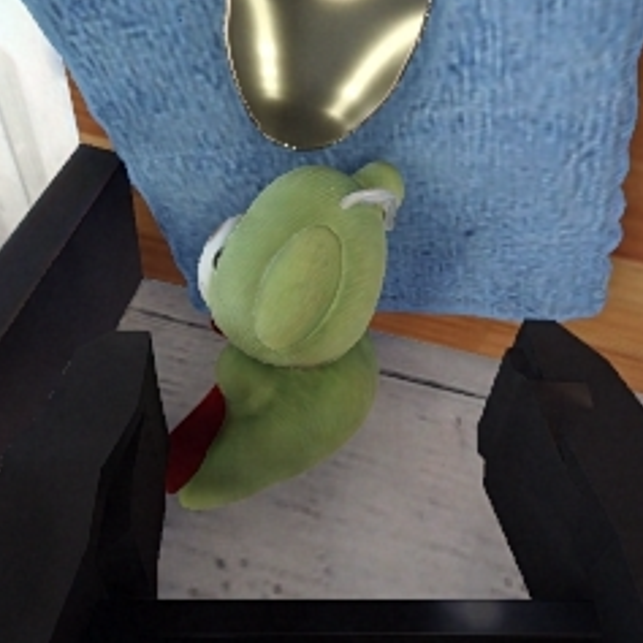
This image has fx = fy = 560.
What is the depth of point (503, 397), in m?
0.087
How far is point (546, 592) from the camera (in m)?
0.076
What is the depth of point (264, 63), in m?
0.097
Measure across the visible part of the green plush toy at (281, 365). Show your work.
Physical size ≈ 6.0 cm
Opposite edges: (259, 490), (317, 165)
Size in pixels = sqrt((317 - 259)^2 + (490 - 165)^2) = 330 px
